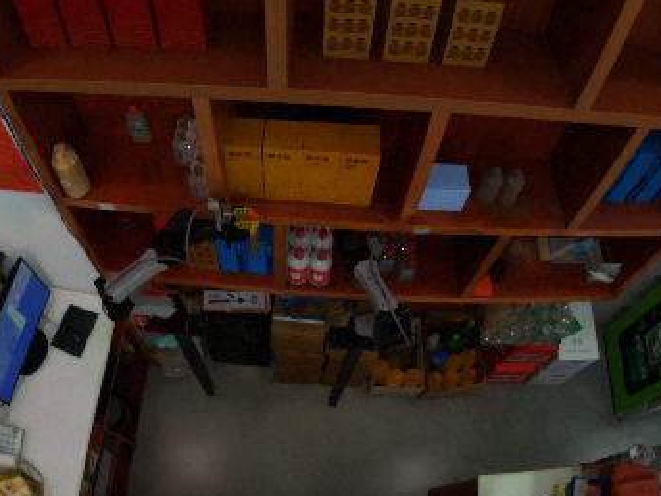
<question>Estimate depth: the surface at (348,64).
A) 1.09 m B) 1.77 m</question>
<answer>A)</answer>
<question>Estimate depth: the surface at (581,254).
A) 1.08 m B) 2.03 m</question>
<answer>B)</answer>
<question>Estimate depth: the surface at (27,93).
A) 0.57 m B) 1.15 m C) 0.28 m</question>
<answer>B)</answer>
